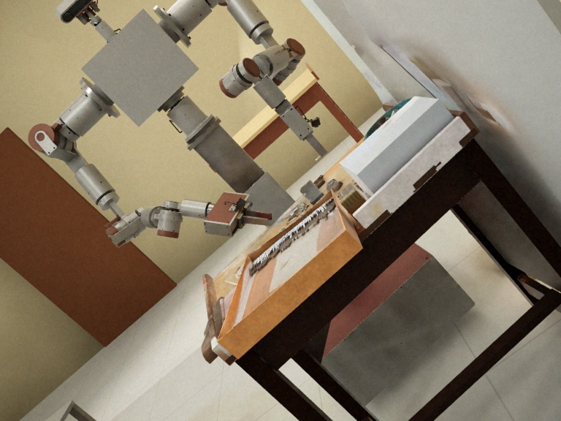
how far is it the shallow orange-brown tray at (291, 286) to point (332, 194)
In m, please.
Answer:
about 0.30m
So is the white box at (393, 137) further from the camera than 0.6m, would you say?
Answer:
yep
Which is the more faraway one, point (277, 196) or the shallow orange-brown tray at (291, 286)?
Answer:
point (277, 196)
Who's closer to the camera, point (332, 194) or point (410, 310)?
Answer:
point (332, 194)
Tell me how far into the scene point (391, 308) sits, measured from the camera. In m, please.
Answer:
about 2.02m
What's the camera depth reading for point (350, 249) in m?
Answer:
about 1.18m
Where along the depth axis is point (434, 36), counting from the camera in m?
Answer:
about 1.20m
